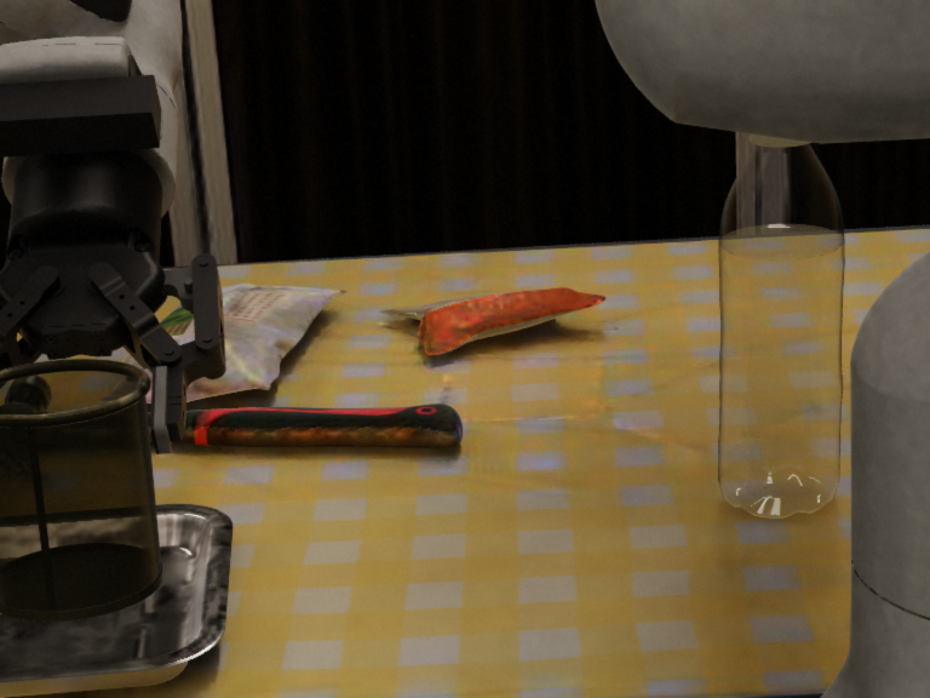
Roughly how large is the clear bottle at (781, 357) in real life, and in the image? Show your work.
True size ≈ 18.8 cm
Opposite edges: (781, 147), (781, 518)
Size in pixels = 518 - 147 = 371 px
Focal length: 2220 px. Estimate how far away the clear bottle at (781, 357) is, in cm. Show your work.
Distance from the camera = focal length · true size / size in pixels = 2220 · 18.8 / 371 = 112.5 cm
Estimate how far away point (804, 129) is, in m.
0.620
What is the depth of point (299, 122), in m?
1.894
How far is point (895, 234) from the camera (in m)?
1.579
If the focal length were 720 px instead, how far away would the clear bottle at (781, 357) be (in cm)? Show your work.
Distance from the camera = focal length · true size / size in pixels = 720 · 18.8 / 371 = 36.5 cm
